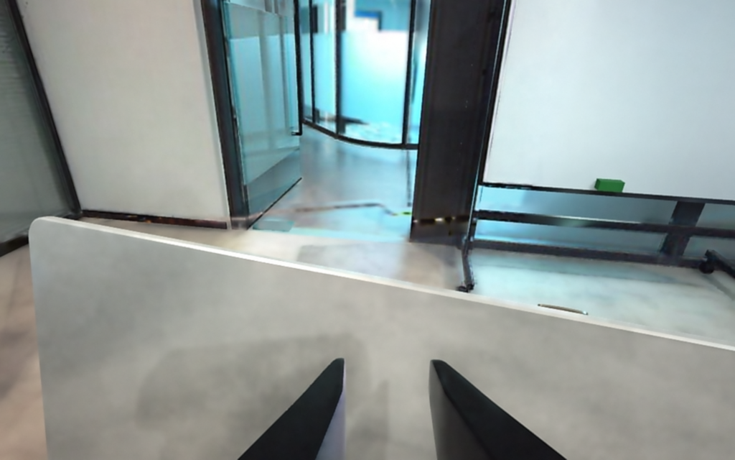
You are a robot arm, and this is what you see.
Along the camera's viewing axis, the spot at (731, 6) is 1.32 m out.
Taking depth into account, the spot at (733, 1) and the spot at (639, 185) are 0.68 m apart.
The distance between the lens and the spot at (639, 185) is 1.61 m.
The range from the camera to the spot at (685, 95) is 1.45 m.
